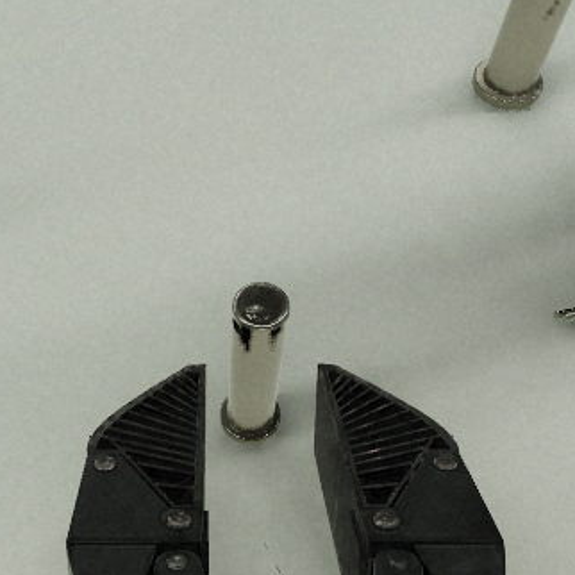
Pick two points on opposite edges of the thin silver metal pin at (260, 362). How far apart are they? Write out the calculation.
True span ≈ 1.3 cm
Edge pixels: (230, 360), (282, 365)
Apparent span = √((282 - 230)² + (365 - 360)²) = 52 px
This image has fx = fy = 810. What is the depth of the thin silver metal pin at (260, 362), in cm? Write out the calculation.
Distance from the camera = focal length · true span / apparent span = 810 · 1.3 / 52 = 20.2 cm
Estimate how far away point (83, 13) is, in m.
0.339
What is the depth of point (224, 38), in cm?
33.1
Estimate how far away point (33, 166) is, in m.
0.297
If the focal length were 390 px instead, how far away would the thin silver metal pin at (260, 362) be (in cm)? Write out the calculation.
Distance from the camera = focal length · true span / apparent span = 390 · 1.3 / 52 = 9.8 cm
